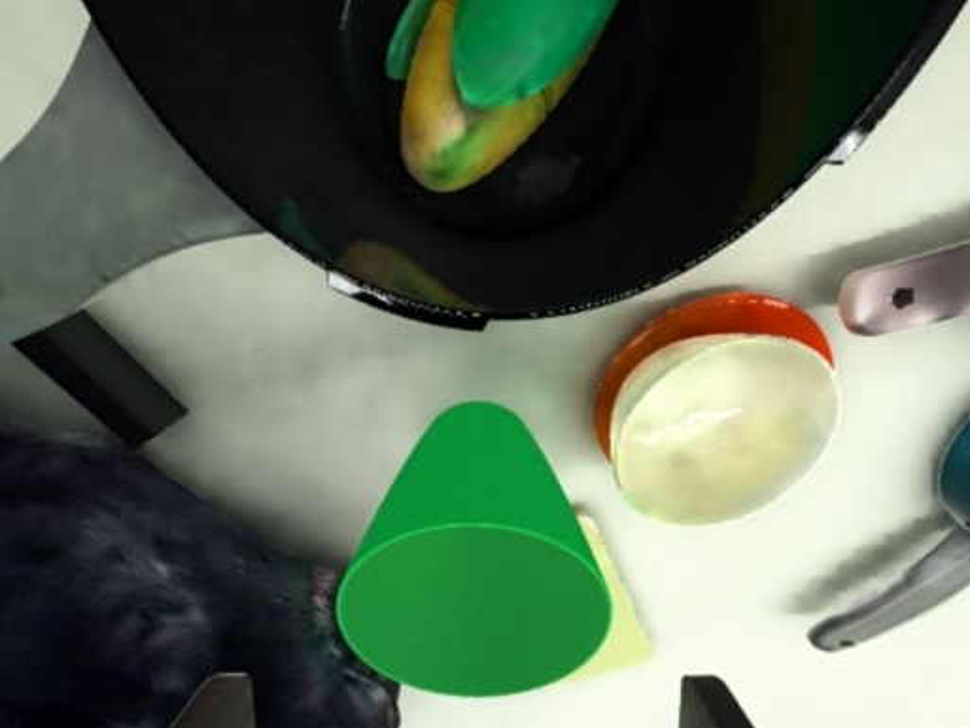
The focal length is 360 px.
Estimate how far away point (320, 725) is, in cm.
11.4
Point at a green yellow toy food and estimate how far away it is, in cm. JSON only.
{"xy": [477, 2], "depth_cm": 7.6}
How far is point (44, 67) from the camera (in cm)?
11.7
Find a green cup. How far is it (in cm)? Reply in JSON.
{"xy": [492, 609], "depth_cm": 13.6}
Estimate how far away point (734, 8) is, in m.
0.082
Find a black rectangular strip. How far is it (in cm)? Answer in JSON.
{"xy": [95, 382], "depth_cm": 14.0}
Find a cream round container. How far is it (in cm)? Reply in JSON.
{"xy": [738, 409], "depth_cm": 15.7}
